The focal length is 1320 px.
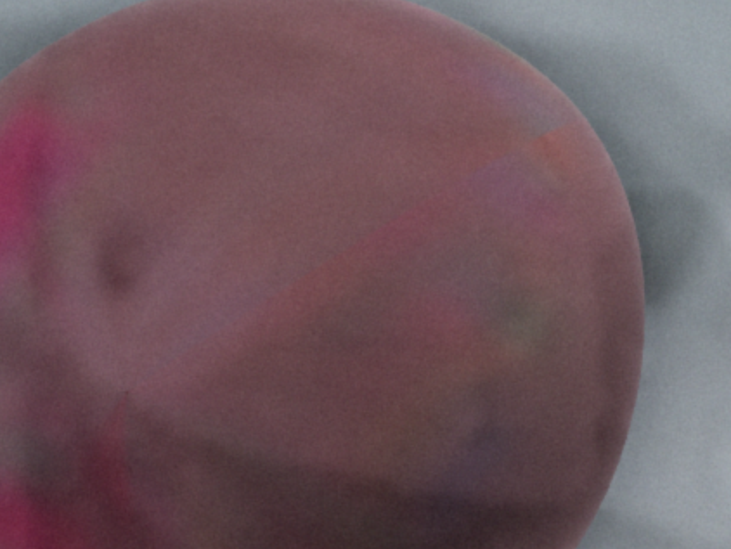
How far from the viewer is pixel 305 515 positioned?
9.4 cm

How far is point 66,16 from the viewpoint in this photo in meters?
0.143

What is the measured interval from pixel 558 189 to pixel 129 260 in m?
0.034

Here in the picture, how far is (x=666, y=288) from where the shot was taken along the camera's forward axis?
0.144 metres

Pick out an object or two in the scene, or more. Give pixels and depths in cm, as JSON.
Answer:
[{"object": "pink ball", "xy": [300, 303], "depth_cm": 9.2}]

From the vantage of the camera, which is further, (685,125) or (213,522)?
(685,125)

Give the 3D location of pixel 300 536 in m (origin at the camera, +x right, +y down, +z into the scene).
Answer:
(-0.005, 0.019, 0.094)

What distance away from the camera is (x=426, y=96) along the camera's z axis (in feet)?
0.330

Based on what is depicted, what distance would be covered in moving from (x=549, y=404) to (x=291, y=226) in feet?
0.082

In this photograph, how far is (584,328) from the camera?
0.104 metres

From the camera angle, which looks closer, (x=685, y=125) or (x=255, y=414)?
(x=255, y=414)

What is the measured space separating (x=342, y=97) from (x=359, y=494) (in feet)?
0.095

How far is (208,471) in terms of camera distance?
91 mm

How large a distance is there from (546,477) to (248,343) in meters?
0.027

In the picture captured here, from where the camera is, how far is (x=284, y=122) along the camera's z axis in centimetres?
9.6

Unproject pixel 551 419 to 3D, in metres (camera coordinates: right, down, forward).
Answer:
(0.014, 0.011, 0.102)

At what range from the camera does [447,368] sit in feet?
0.313

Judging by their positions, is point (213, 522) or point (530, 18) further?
point (530, 18)
